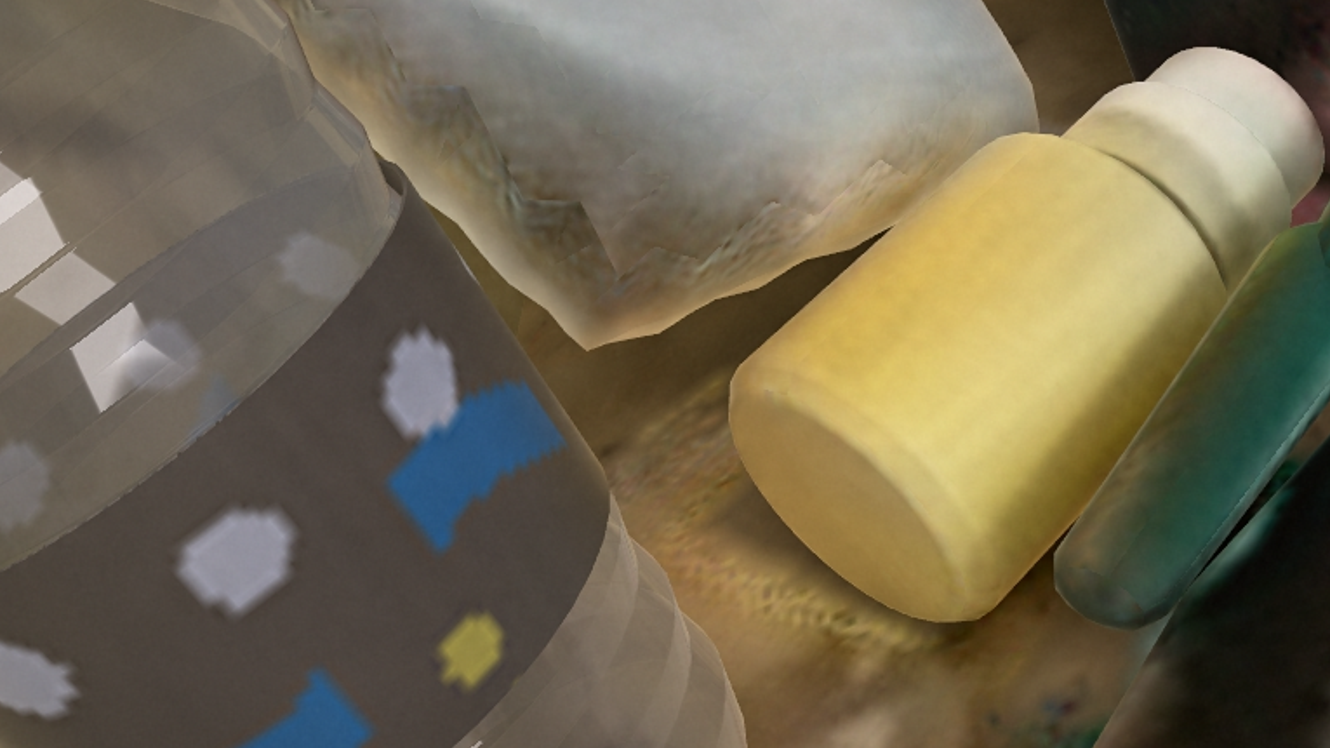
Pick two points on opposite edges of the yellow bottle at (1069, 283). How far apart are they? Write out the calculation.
Real size ≈ 7.2 cm
Edge pixels: (807, 546), (1278, 74)
Size in the image = sqrt((1278 - 807)^2 + (546 - 74)^2) = 667 px
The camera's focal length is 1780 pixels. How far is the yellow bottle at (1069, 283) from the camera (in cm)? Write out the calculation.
Distance from the camera = focal length * real size / size in the image = 1780 * 7.2 / 667 = 19.2 cm
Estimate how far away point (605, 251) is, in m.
0.177
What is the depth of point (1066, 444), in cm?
17.5
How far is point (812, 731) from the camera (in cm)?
18.9
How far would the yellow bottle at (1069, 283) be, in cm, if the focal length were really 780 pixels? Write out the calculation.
Distance from the camera = focal length * real size / size in the image = 780 * 7.2 / 667 = 8.4 cm
